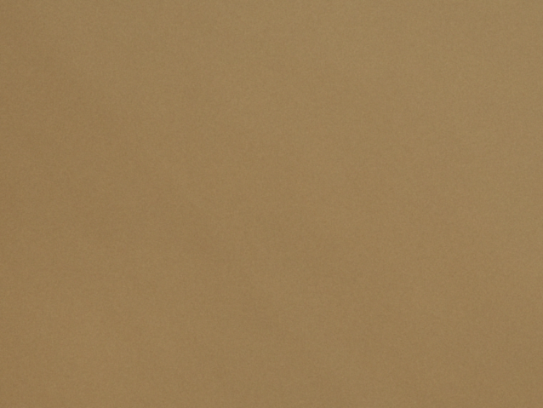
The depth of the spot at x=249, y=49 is 0.841m.
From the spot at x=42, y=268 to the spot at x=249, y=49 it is 0.100m.
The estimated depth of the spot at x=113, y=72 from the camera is 0.859m.
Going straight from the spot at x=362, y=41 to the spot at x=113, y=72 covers 0.069m.
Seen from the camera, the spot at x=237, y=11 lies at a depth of 0.836m.
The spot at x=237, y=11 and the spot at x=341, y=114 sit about 0.037m from each other.
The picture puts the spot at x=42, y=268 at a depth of 0.903m.
